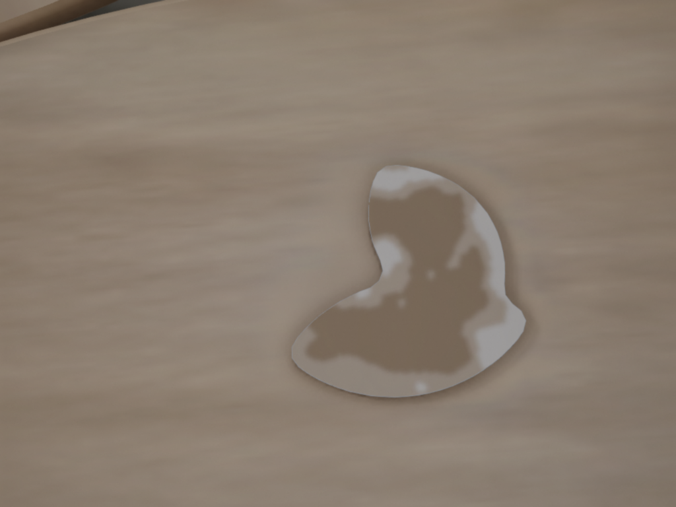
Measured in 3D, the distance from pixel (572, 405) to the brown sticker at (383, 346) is 0.050 metres.
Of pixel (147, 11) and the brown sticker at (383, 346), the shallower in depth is the brown sticker at (383, 346).
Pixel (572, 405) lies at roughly 0.291 metres from the camera.
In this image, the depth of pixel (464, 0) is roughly 0.338 metres.
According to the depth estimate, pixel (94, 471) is 0.295 metres from the camera.
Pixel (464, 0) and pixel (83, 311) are 0.143 metres apart.
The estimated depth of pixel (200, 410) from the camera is 0.298 metres.
